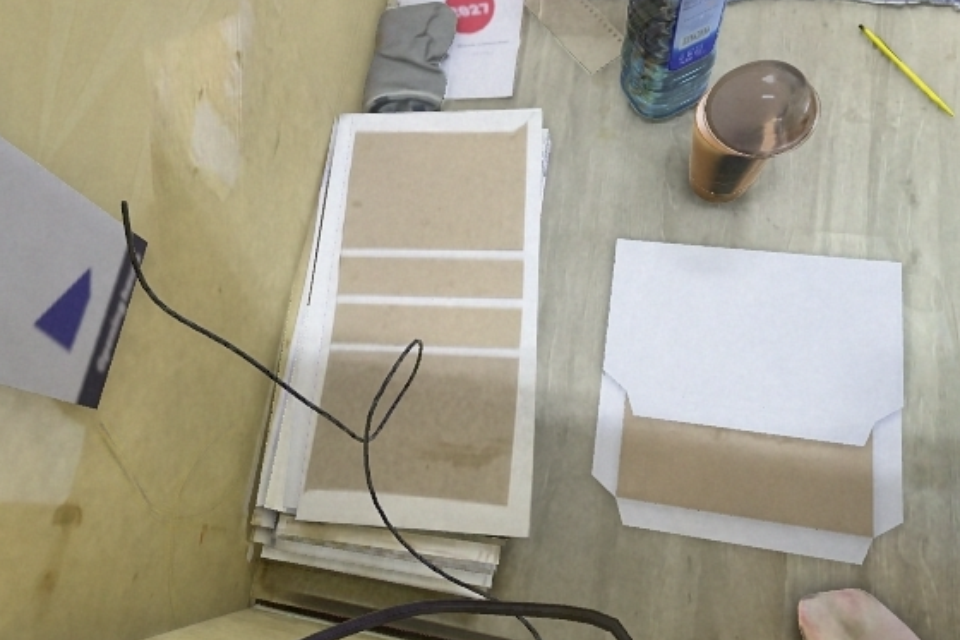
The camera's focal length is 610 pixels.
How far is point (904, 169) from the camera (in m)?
0.601
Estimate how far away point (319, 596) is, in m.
0.575
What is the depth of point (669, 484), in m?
0.552
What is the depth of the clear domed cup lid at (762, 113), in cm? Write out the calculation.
Physical size ≈ 8.0 cm
Endpoints: (739, 66), (783, 154)
Apparent size = √((783 − 739)² + (154 − 66)²) = 98 px
Distance = focal length × physical size / apparent size = 610 × 8.0 / 98 = 49.8 cm
